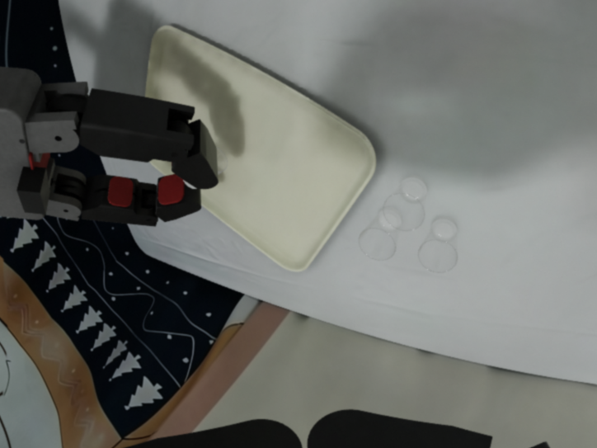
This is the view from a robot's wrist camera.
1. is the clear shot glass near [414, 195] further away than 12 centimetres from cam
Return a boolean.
true
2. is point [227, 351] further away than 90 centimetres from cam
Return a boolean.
false
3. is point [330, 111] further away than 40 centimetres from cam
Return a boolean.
false
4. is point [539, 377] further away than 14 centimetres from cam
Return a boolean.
true
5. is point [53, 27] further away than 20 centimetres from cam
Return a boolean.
true
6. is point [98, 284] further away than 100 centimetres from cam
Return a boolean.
false
